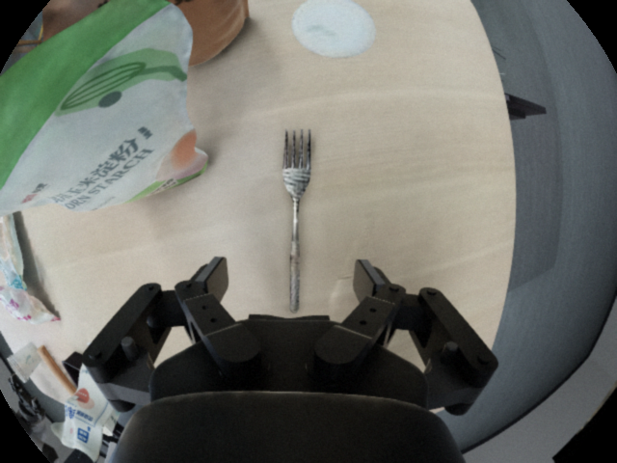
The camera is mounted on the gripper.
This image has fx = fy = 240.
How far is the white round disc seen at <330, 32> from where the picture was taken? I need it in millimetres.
162 millimetres
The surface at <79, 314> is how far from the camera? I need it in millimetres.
228 millimetres
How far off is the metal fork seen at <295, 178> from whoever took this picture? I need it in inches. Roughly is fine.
8 inches
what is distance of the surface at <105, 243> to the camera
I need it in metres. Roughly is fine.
0.20 metres
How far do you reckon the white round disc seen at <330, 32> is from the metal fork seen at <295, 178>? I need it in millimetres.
143 millimetres
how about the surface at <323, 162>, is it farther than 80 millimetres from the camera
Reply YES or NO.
YES
